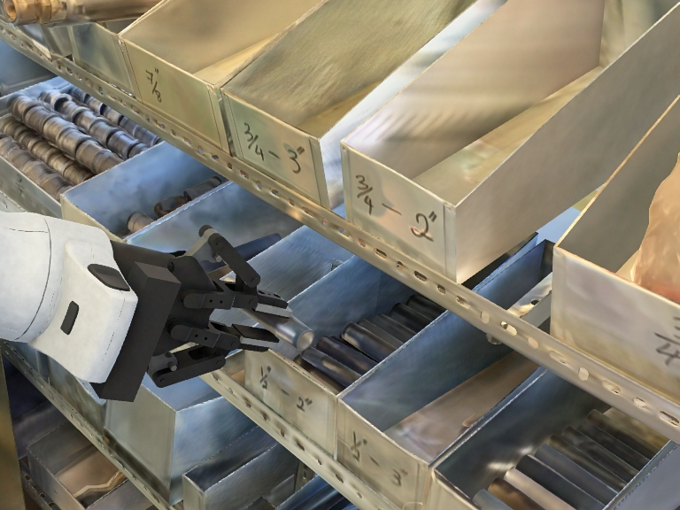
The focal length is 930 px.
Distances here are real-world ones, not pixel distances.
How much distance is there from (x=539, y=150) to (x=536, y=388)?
267 mm

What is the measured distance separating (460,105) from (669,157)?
0.17 meters

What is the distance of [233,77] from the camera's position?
713 mm

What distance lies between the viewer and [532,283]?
95.6 cm

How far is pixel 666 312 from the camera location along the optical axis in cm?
50.4

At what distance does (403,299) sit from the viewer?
1.06 m

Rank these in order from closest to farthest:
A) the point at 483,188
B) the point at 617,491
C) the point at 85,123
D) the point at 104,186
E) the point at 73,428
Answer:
1. the point at 483,188
2. the point at 617,491
3. the point at 104,186
4. the point at 85,123
5. the point at 73,428

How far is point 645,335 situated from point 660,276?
0.03 meters

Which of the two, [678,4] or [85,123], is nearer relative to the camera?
[678,4]

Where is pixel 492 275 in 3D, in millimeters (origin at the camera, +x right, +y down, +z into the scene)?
(149, 20, 905)

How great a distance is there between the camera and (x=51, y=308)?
60.6cm

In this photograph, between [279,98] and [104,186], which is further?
[104,186]

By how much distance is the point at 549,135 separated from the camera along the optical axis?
23.98 inches

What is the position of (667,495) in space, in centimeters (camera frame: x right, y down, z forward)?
(27.1, 19.9, 76.8)

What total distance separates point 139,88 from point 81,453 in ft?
3.04

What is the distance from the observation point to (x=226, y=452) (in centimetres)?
111.7

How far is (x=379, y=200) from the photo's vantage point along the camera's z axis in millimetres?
636

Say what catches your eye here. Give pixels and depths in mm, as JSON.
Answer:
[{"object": "empty metal bin", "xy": [186, 74], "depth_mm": 729}]
